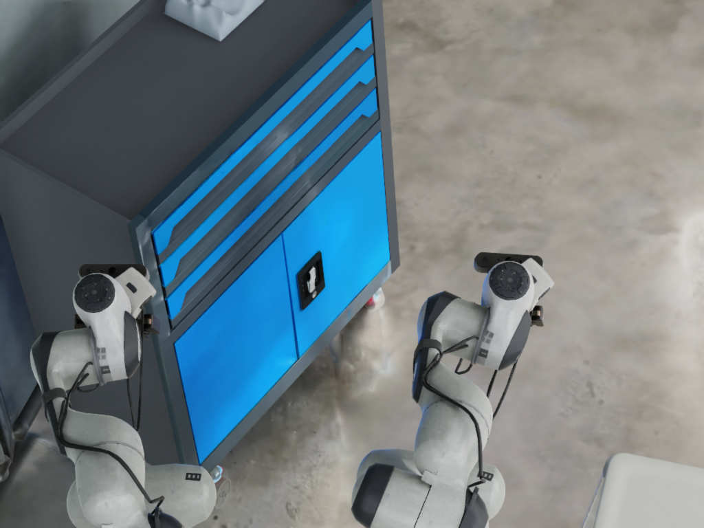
how far away is the blue drawer near [287, 188] from the plain blue cabinet door near [220, 381]
(1) 0.69 m (2) 0.45 m (3) 0.30 m (4) 1.04 m
-> (2)
What's the as-the-crow-flies distance from the spot at [472, 351] to the spot at [610, 502]?
(1) 0.79 m (2) 0.39 m
-> (1)
checking depth order, the spot at [285, 187] or the spot at [359, 520] nearer the camera?
(1) the spot at [359, 520] (2) the spot at [285, 187]
-> (1)
